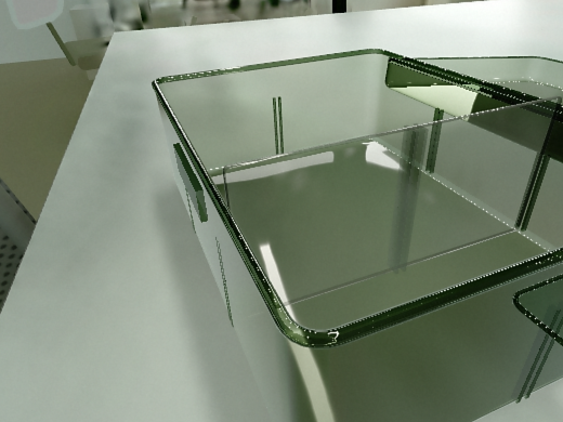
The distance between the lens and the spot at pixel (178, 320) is 129 mm.
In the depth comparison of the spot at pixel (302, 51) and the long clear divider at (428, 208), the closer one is the long clear divider at (428, 208).
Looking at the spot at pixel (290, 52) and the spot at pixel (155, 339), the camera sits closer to the spot at pixel (155, 339).
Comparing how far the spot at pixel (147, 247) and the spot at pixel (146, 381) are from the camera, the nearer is the spot at pixel (146, 381).
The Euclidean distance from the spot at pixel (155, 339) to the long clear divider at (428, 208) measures 93 mm.
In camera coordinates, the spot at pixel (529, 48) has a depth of 419 mm.
